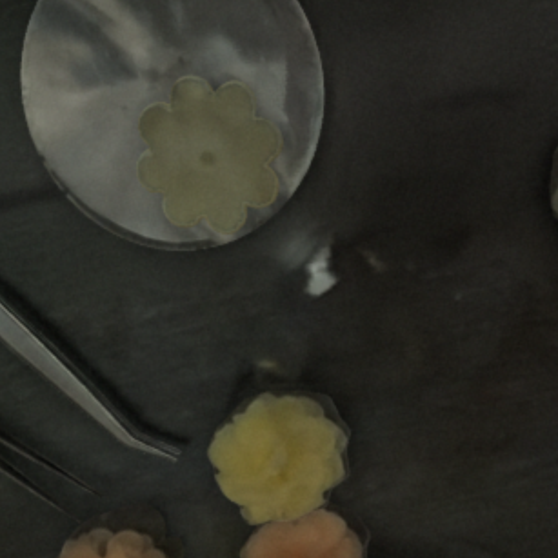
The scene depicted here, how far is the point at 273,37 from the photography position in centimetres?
14.2

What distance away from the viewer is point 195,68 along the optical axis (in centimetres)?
14.3

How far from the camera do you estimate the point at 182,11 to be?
14.2cm

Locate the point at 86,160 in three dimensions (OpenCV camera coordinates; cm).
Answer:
(-6.4, -3.7, 14.6)

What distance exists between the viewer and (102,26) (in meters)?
0.142

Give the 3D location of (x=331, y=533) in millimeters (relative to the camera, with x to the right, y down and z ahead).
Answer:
(20, 100, 154)

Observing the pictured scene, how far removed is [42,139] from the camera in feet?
0.477

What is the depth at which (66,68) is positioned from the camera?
0.143 m

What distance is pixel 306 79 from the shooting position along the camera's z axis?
0.469 feet

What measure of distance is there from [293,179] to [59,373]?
0.351 ft

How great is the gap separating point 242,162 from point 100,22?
60mm

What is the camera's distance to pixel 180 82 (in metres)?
0.142

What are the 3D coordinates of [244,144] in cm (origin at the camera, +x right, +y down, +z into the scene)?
(-1.1, -4.2, 14.3)

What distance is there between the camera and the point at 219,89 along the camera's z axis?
0.142 m

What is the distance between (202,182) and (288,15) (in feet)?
0.186
